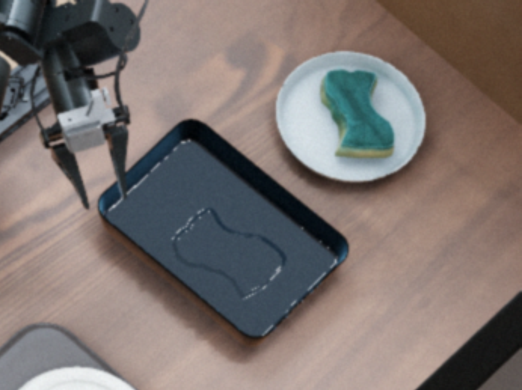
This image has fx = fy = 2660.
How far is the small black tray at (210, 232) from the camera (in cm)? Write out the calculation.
True size ~ 26.4 cm
Opposite edges: (138, 161), (304, 299)
Apparent size = sqrt((304 - 138)**2 + (299 - 161)**2) = 216 px
Distance from the camera = focal length * true size / apparent size = 2660 * 26.4 / 216 = 325.1 cm
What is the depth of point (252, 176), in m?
3.247
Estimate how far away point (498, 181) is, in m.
3.295
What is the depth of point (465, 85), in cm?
334.9
